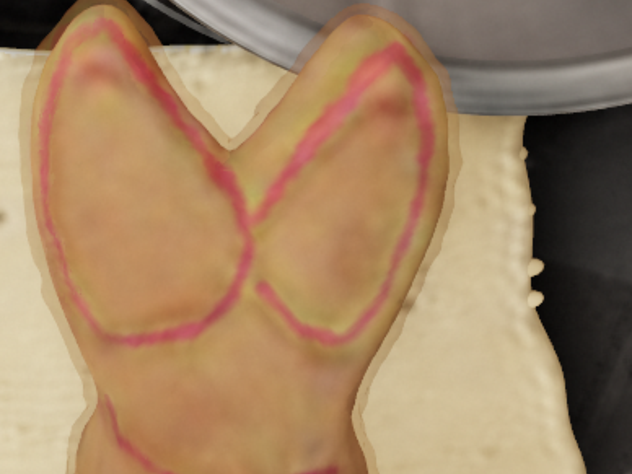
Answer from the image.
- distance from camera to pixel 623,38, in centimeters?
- In this image, the depth of pixel 623,38 is roughly 14.3cm.
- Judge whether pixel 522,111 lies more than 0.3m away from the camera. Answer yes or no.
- no
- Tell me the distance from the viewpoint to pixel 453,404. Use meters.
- From the lens, pixel 453,404 is about 0.182m away.
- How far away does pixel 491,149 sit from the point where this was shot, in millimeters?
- Pixel 491,149 is at a depth of 167mm.
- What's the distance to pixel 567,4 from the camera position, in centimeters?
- Seen from the camera, pixel 567,4 lies at a depth of 14.9cm.
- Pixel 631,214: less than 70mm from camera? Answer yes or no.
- no
